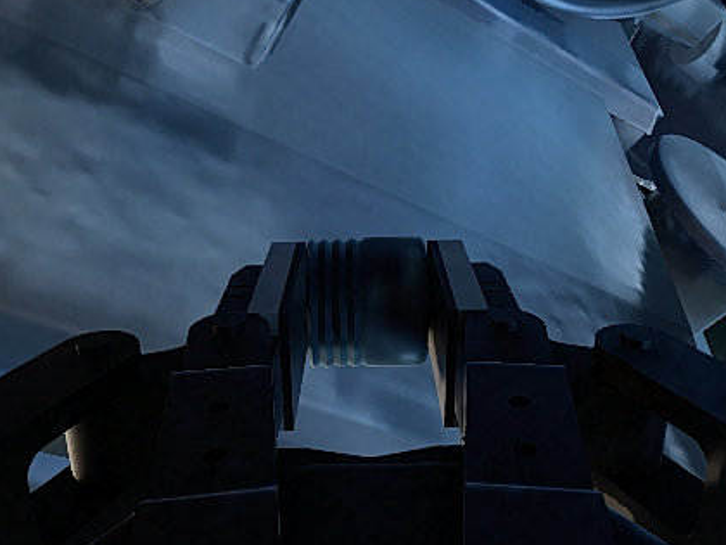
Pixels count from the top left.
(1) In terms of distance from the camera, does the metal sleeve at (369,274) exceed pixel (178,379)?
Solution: yes
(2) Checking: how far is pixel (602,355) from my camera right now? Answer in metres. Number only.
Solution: 0.107
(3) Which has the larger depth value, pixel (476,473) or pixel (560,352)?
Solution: pixel (560,352)
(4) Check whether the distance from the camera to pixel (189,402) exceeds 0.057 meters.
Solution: yes
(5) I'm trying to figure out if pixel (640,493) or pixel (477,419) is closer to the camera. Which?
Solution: pixel (477,419)
